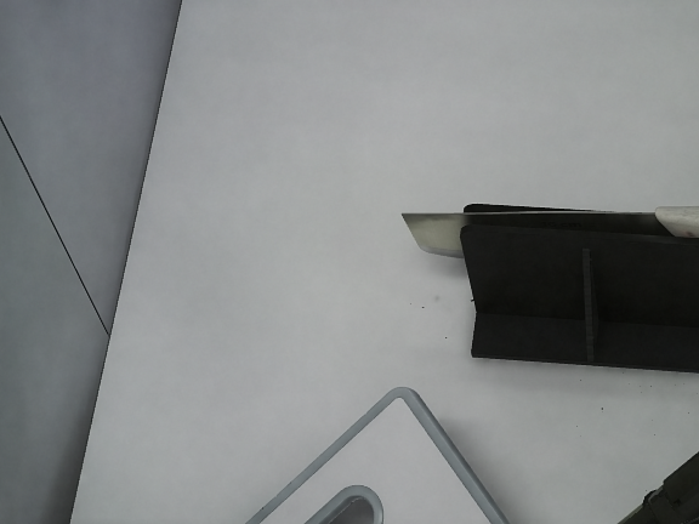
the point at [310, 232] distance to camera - 1.67 m
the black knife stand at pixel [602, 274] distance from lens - 1.54 m
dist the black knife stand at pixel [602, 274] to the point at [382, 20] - 0.30 m
